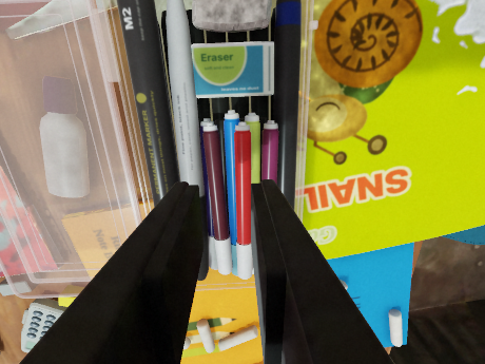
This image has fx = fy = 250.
how much do we shift the wrist sideways to center the fingers on the maroon felt pen near (x=219, y=216)
Answer in cm. Return JSON. Count right as positive.
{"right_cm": -0.6}
Shift needed to aim at the purple felt pen near (x=271, y=171), excluding any forward motion, in cm? Return JSON. Count right and up as positive.
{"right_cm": 2.1, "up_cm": 0.0}
Quick check: fingertips to the black pen near (x=289, y=142), along the approach axis, how far, in cm? Return JSON.
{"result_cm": 5.0}
For the fingers to point straight at the permanent marker near (x=147, y=70), how much horizontal and vertical travel is needed, in cm? Return JSON. Count right and up as positive.
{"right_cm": -3.4, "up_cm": 4.5}
What lateral correction lines the TCP up with the black pen near (x=289, y=142), in cm? Return JSON. Count right as positive.
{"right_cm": 2.9}
Q: in the gripper's frame, how should the end effector translate to align with point (x=368, y=121), in cm? Return JSON. Count right and up as positive.
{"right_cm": 7.9, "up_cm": 2.1}
Is the gripper pointing at point (x=140, y=75) tightly enough, meaning within 4 centimetres? Return JSON.
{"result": false}
In the direction the gripper is pointing, how far off is the purple felt pen near (x=271, y=171), in cm? Return JSON.
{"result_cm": 4.7}
